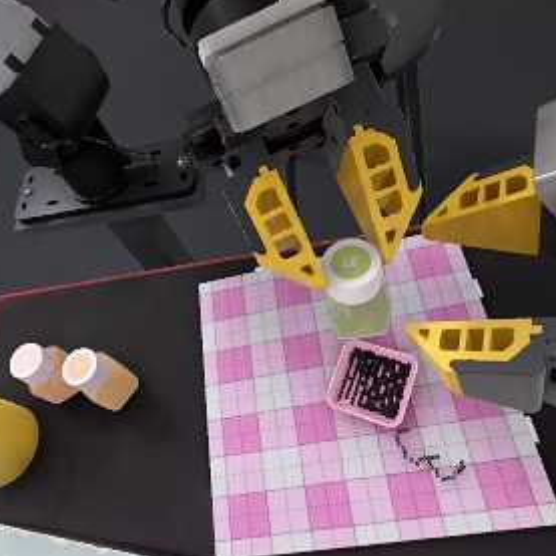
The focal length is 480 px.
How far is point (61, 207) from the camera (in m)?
0.487
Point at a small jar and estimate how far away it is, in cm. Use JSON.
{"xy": [350, 328], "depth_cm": 25.7}
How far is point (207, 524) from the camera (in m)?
0.329
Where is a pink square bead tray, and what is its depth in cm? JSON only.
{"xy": [382, 420], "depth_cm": 32.1}
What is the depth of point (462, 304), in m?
0.346
